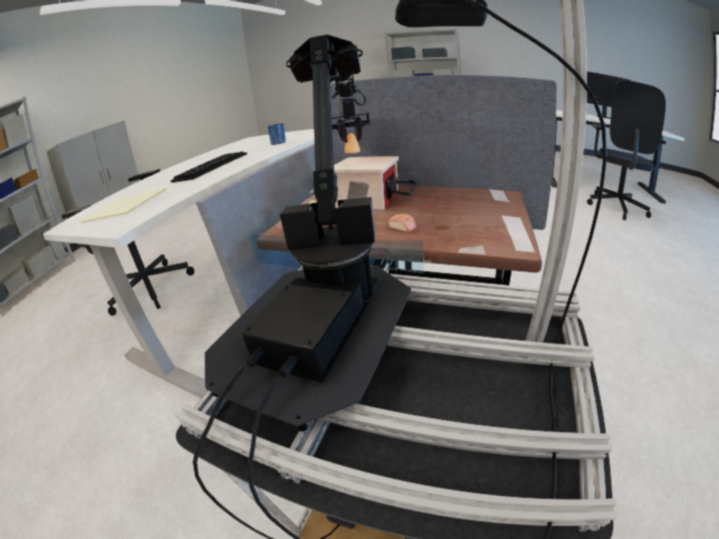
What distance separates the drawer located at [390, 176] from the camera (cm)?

About 78.1 cm.

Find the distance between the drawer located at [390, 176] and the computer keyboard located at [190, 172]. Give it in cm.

About 77.2 cm.

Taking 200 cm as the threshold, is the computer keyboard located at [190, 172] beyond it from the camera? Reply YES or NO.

NO.

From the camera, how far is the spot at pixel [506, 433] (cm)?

About 24.5 cm.

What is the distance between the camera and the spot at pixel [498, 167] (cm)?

About 79.9 cm.

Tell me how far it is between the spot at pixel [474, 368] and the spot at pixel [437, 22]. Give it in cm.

About 37.1 cm.

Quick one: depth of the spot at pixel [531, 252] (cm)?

About 52.9 cm.

